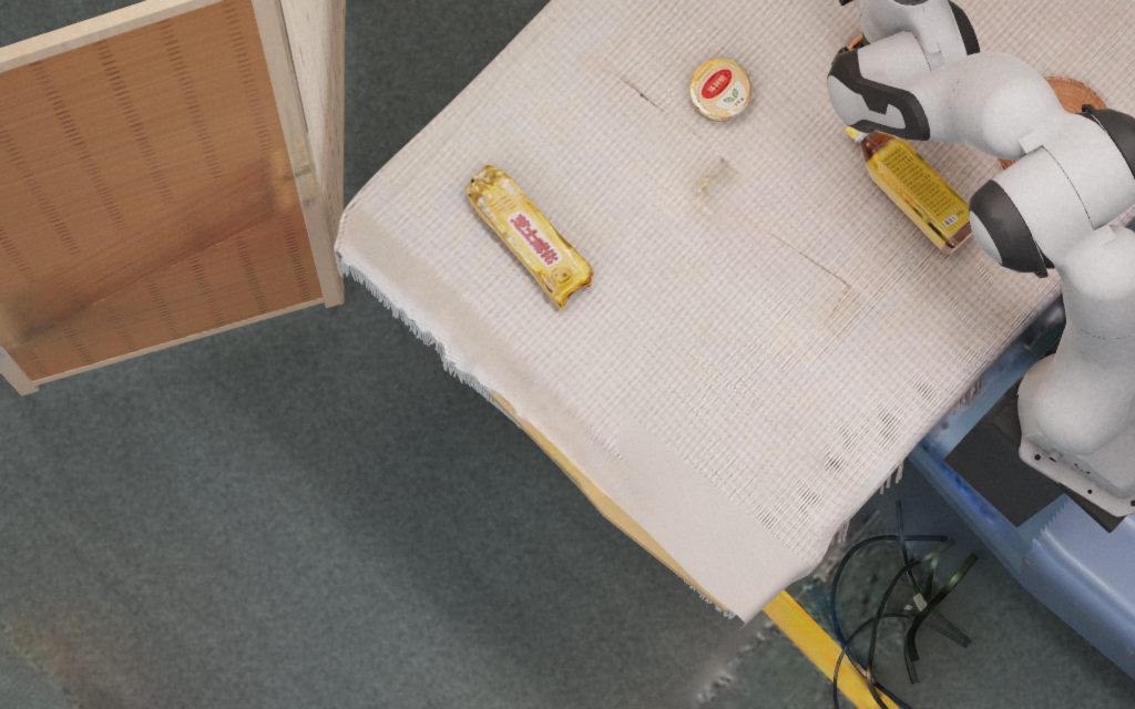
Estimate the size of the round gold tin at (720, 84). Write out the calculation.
True size ≈ 8.2 cm
Edge pixels: (720, 58), (720, 121)
Size in pixels = 121 - 58 = 63 px
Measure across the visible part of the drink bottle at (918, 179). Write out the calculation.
True size ≈ 6.7 cm
Edge pixels: (895, 202), (932, 167)
Size in pixels = √((932 - 895)² + (202 - 167)²) = 51 px
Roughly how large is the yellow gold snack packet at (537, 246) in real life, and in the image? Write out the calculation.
True size ≈ 19.8 cm
Edge pixels: (474, 176), (577, 290)
Size in pixels = √((577 - 474)² + (290 - 176)²) = 154 px
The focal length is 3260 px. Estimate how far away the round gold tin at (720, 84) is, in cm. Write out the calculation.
Depth = focal length × true size / size in pixels = 3260 × 8.2 / 63 = 424.3 cm
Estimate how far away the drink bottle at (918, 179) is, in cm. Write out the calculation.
Depth = focal length × true size / size in pixels = 3260 × 6.7 / 51 = 428.3 cm
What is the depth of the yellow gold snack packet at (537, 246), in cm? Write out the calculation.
Depth = focal length × true size / size in pixels = 3260 × 19.8 / 154 = 419.1 cm
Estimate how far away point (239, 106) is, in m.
3.678
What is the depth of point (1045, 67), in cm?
422.0
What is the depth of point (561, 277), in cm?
411.3
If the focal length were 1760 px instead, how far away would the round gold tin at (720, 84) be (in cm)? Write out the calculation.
Depth = focal length × true size / size in pixels = 1760 × 8.2 / 63 = 229.1 cm
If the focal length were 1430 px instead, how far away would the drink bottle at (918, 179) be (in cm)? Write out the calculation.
Depth = focal length × true size / size in pixels = 1430 × 6.7 / 51 = 187.9 cm
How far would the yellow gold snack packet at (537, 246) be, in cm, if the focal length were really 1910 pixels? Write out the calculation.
Depth = focal length × true size / size in pixels = 1910 × 19.8 / 154 = 245.6 cm
